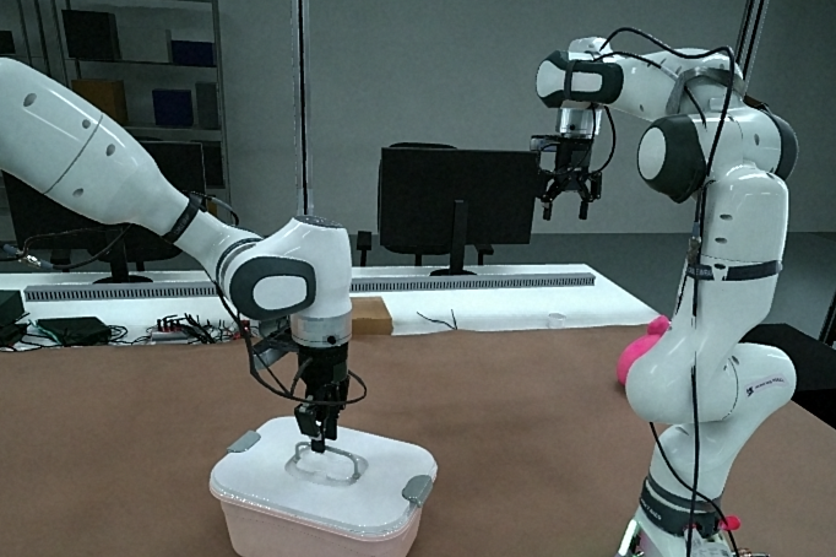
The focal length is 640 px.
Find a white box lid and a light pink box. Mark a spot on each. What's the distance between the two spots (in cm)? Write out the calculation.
White box lid: at (278, 468), depth ≈ 102.4 cm
Light pink box: at (281, 549), depth ≈ 99.5 cm
Difference across the image ≈ 12.1 cm
Depth difference = 102.4 - 99.5 = 2.9 cm
Distance = sqrt(difference across the image^2 + depth difference^2) = sqrt(12.1^2 + 2.9^2) = 12.4 cm
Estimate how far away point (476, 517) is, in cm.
118.0
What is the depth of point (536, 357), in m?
1.835
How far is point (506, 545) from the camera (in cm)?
111.6
